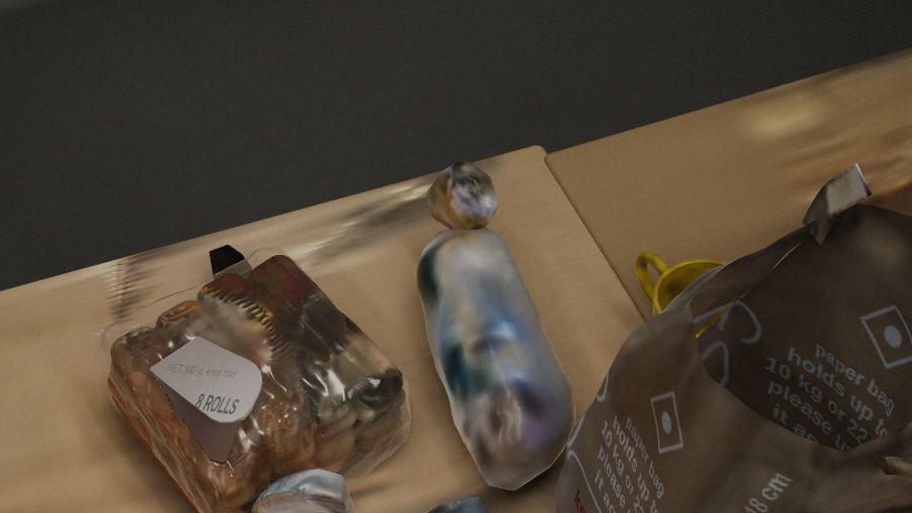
Edge to edge, how wide is the glossy rounded cylinder (m)? Number only.
Answer: 0.10
Camera-to-glossy rounded cylinder range (m)? Number only.
Answer: 1.37
How far is the paper bag at <673, 493> from where the picture was taken (m)? Number only.
Answer: 1.08
